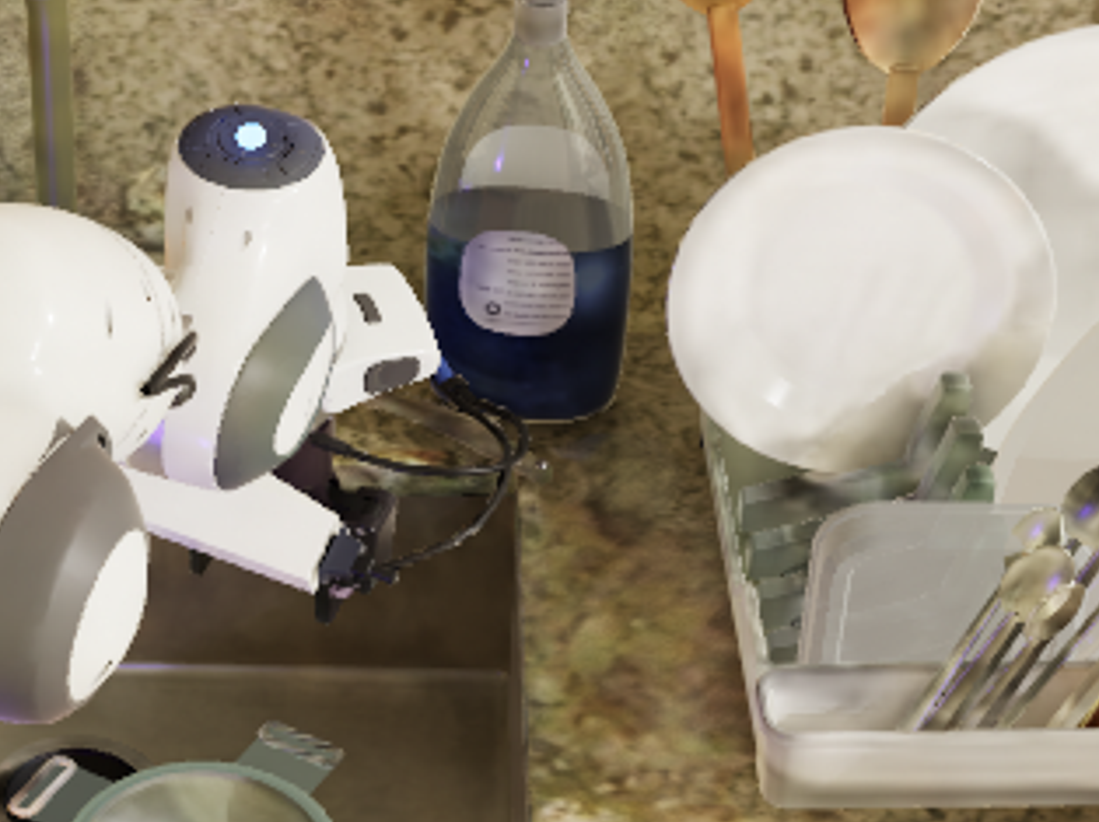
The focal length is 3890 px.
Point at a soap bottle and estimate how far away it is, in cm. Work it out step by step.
Position in the image: (488, 260)
Opposite edges: (427, 227), (632, 227)
Size in pixels = 632 - 427 = 205 px
True size: about 11.1 cm
Distance = focal length * true size / size in pixels = 3890 * 11.1 / 205 = 210.6 cm
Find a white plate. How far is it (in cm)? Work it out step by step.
Position in the image: (904, 274)
Opposite edges: (676, 360), (1042, 228)
Size in pixels = sqrt((1042 - 676)^2 + (360 - 228)^2) = 389 px
True size: about 19.6 cm
Distance = focal length * true size / size in pixels = 3890 * 19.6 / 389 = 196.0 cm
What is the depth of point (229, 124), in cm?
183.3
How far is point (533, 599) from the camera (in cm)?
207.7
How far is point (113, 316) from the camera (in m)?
1.52
